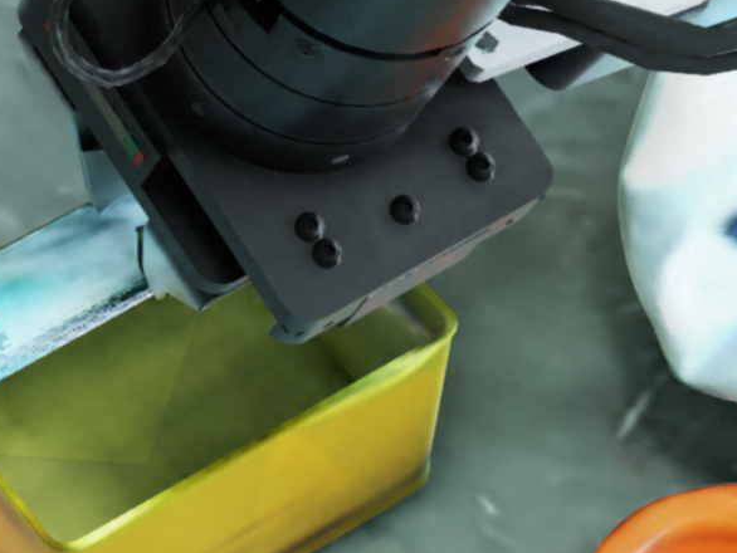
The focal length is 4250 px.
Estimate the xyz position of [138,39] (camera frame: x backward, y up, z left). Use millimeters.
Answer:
(-805, 45, 44)

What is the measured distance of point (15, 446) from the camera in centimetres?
96.6

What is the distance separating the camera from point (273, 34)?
762 mm

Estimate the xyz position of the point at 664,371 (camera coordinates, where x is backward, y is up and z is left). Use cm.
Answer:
(-100.3, -2.2, -7.0)

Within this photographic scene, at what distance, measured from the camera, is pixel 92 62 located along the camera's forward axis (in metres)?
0.810

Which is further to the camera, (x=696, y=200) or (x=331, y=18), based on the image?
(x=696, y=200)

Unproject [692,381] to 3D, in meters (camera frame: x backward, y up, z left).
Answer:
(-0.937, -0.023, -0.071)

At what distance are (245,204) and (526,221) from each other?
23.4cm

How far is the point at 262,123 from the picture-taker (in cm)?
78.8

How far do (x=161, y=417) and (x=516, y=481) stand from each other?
0.083 meters

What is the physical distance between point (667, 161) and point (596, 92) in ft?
0.303

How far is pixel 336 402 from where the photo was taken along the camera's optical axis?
0.913 m

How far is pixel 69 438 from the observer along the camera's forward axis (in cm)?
96.9

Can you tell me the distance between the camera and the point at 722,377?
0.935 meters

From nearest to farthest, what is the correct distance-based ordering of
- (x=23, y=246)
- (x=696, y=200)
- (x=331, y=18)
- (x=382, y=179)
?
(x=331, y=18), (x=382, y=179), (x=23, y=246), (x=696, y=200)

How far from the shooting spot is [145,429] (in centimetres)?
97.3

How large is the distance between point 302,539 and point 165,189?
156 millimetres

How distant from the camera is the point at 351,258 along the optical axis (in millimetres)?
803

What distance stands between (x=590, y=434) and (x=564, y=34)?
0.725 feet

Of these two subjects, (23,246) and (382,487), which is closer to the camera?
(23,246)

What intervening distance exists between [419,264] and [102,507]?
0.176m

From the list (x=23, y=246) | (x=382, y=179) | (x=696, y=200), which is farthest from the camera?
(x=696, y=200)
